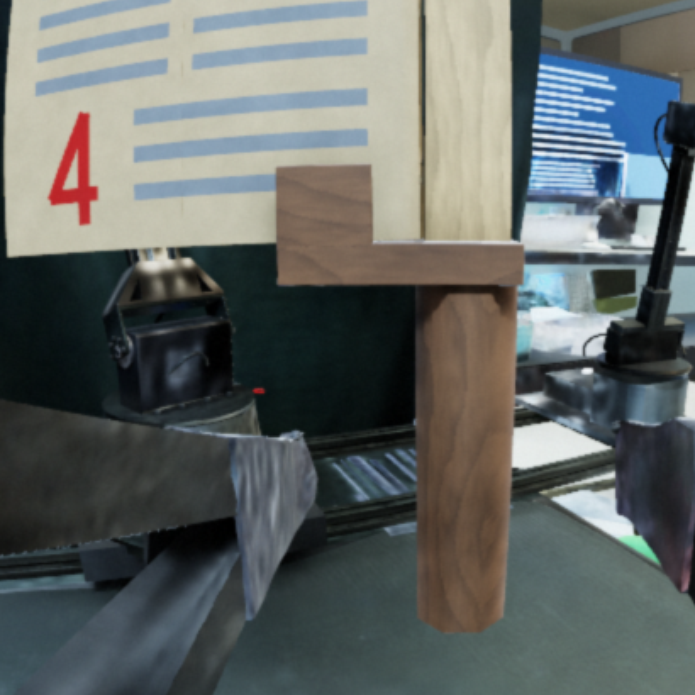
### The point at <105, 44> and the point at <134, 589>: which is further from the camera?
The point at <105, 44>

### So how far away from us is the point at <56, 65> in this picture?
4.3 inches

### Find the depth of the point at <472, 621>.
4.6 inches

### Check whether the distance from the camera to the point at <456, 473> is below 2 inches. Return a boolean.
False

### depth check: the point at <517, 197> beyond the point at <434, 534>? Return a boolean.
True

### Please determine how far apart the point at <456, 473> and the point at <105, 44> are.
4.1 inches

